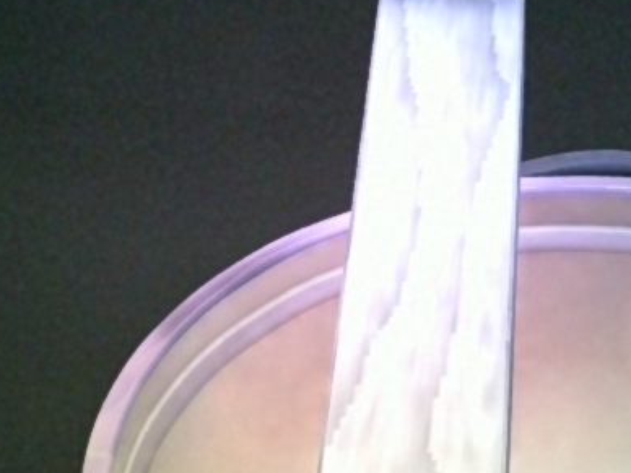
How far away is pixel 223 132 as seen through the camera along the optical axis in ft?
1.465

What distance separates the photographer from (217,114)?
1.481 ft

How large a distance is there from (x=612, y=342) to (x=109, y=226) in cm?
11.1

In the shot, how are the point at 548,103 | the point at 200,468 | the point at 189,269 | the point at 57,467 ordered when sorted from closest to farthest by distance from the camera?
the point at 200,468, the point at 57,467, the point at 189,269, the point at 548,103

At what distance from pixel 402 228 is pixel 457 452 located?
0.025m

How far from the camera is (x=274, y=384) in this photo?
0.330 m

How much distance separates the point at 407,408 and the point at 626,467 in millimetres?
194

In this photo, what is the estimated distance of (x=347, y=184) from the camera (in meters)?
0.432

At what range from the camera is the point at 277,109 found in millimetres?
452

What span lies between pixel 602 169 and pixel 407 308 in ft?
0.597

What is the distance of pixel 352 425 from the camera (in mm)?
163

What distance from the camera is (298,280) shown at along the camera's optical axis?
32.8cm

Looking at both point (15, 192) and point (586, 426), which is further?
point (15, 192)

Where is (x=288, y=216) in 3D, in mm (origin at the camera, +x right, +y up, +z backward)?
(-5, 3, -425)

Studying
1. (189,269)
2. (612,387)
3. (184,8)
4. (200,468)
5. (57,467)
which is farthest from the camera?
(184,8)

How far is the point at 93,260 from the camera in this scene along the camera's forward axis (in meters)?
0.417

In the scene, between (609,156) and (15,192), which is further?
(15,192)

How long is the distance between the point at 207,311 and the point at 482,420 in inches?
6.12

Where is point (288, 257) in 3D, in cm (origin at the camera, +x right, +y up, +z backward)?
(-0.3, -0.3, -32.5)

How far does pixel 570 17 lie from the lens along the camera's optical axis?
47.4 centimetres

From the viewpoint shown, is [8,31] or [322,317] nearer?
[322,317]

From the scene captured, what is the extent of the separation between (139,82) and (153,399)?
0.528 ft

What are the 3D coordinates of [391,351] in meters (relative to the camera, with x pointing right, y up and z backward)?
(0.005, -0.008, -0.169)
